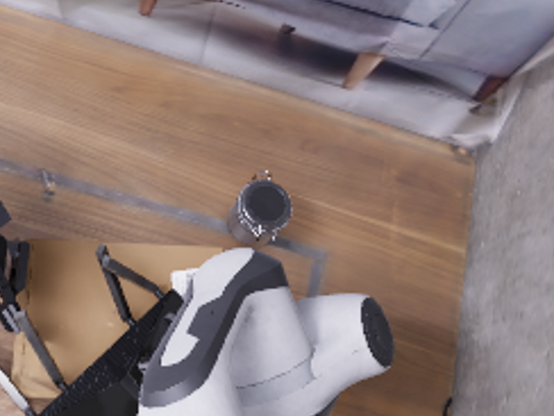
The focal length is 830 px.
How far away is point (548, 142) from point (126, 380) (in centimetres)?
67.6

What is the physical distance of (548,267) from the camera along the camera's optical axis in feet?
3.771

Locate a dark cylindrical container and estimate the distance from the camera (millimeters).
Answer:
(250, 217), 1182 millimeters

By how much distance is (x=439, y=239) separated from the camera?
1.360 metres

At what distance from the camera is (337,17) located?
117.8 cm

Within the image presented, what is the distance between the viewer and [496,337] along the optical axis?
3.994ft

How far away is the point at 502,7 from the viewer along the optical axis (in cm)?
109.6

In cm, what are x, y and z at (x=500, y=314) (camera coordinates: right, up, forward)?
(29.9, -14.3, 122.4)

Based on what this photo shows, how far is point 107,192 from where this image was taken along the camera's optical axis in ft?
4.017

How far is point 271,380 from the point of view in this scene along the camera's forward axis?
780 mm

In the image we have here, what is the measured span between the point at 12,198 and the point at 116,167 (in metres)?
0.166

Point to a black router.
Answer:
[110, 396]

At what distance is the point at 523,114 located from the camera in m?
1.341

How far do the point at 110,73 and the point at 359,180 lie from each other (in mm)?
431

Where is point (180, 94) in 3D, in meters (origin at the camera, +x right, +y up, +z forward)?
(-0.155, 0.182, 1.313)
